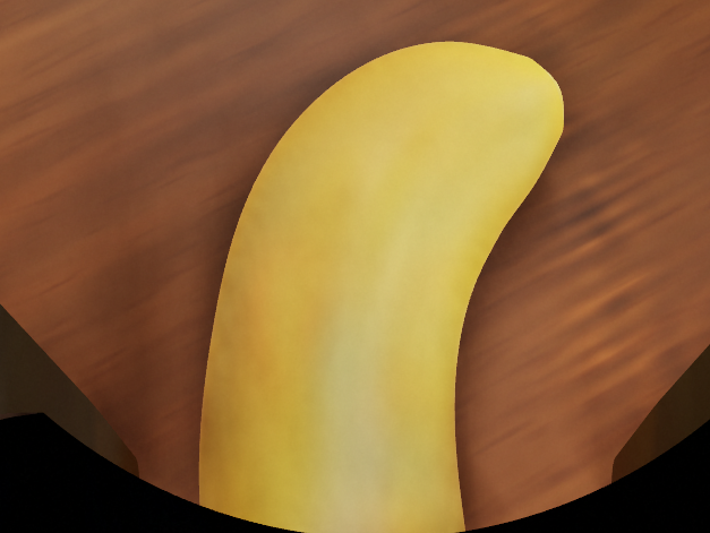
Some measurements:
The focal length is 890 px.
### camera to the yellow banana located at column 327, row 346 distance pls
[millimeters]
Roughly 91 mm

### Give me the direct distance from the yellow banana located at column 327, row 346 to the spot at column 365, row 345. [millimeters]
Roughly 4 mm

### Please identify which of the spot at column 576, row 344 and the spot at column 365, row 345 is nearest the camera.
The spot at column 365, row 345

### Pick the farther one: the spot at column 566, row 456 or the spot at column 366, row 490.
The spot at column 566, row 456

### Tell me the distance between the camera and the spot at column 510, row 40. [millimeters]
Roughly 132 mm

### distance camera the spot at column 698, row 175
[millimeters]
Roughly 126 mm

### Let me check the distance from the spot at column 698, row 175 to the spot at column 566, row 456. [millimeters]
Roughly 45 mm

